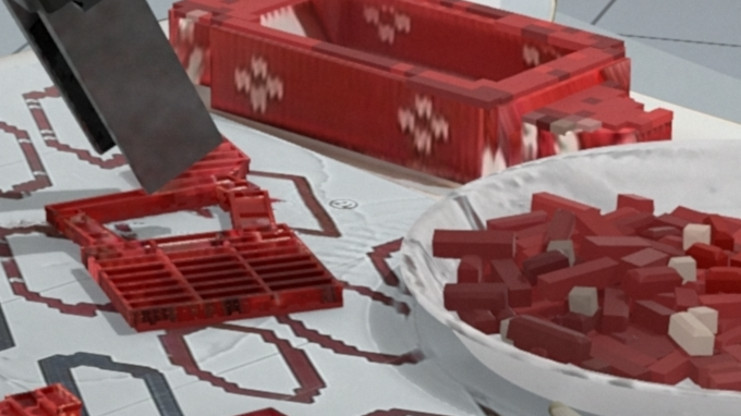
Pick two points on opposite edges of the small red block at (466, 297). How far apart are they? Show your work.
Actual size ≈ 1.6 cm
Edge pixels: (443, 297), (507, 297)
Size in pixels = 507 - 443 = 64 px
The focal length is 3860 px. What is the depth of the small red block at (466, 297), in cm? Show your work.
Depth = focal length * actual size / size in pixels = 3860 * 1.6 / 64 = 96.5 cm
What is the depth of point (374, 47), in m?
1.168
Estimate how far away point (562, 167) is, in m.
1.048
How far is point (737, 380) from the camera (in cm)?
93.0
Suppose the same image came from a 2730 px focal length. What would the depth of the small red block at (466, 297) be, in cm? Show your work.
Depth = focal length * actual size / size in pixels = 2730 * 1.6 / 64 = 68.2 cm
